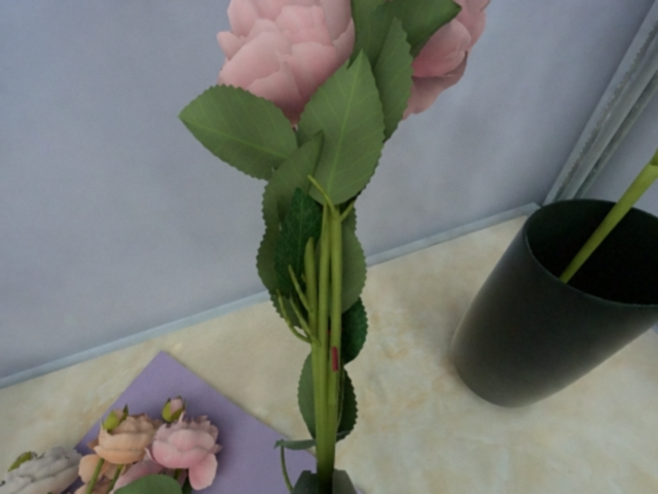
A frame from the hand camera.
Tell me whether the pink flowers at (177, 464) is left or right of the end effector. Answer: Left
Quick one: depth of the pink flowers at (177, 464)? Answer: Approx. 10.3 inches
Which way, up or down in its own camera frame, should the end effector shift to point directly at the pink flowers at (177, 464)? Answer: Down
